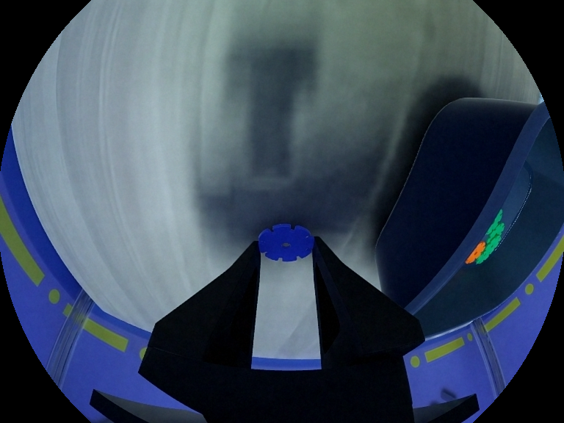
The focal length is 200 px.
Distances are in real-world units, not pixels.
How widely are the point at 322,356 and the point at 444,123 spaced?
5.04 inches

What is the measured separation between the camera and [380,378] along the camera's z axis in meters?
0.030

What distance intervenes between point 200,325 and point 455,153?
0.361 ft

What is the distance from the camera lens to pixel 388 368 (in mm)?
31

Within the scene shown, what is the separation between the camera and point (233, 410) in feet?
0.090

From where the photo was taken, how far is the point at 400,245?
9.0cm

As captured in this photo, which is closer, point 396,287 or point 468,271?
point 396,287

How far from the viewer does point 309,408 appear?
27 mm

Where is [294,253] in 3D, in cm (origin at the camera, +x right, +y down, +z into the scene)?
(0.8, 2.5, 11.5)

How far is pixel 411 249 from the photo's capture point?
7.9 centimetres

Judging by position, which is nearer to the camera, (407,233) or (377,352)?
(377,352)

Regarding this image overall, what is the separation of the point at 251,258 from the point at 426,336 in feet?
0.475

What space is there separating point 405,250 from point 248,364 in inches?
3.86

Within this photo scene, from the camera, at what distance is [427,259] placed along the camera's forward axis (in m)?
0.065

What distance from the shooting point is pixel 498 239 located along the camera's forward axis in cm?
12.8

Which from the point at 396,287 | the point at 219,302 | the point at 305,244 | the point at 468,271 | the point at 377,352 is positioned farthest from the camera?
the point at 468,271

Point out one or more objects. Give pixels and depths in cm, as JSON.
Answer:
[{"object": "blue notched disc", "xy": [283, 236], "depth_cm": 10.4}]

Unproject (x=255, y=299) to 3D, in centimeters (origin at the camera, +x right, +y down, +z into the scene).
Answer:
(-1.4, 4.7, 9.7)
